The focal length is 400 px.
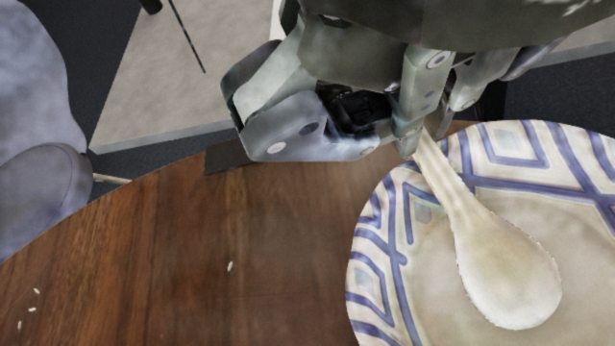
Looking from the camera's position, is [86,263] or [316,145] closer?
[316,145]

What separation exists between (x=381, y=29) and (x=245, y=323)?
205 millimetres

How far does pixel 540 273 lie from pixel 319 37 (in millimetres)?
145

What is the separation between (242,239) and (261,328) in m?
0.058

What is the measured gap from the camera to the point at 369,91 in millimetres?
149

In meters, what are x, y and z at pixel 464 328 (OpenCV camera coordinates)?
(0.076, 0.075, 0.194)

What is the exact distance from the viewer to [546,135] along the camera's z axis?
0.194 meters

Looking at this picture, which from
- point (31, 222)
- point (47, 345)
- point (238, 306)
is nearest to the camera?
point (238, 306)

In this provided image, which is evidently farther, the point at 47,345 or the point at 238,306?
the point at 47,345

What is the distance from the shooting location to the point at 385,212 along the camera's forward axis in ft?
0.671

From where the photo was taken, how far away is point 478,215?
178 millimetres

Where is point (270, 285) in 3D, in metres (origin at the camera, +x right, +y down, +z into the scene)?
(-0.022, 0.067, 0.239)

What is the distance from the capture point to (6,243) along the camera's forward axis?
127.7cm

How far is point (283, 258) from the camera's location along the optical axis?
0.805ft

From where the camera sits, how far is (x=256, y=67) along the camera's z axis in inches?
4.31

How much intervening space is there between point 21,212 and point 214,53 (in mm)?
1000

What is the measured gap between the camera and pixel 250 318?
23.2 cm
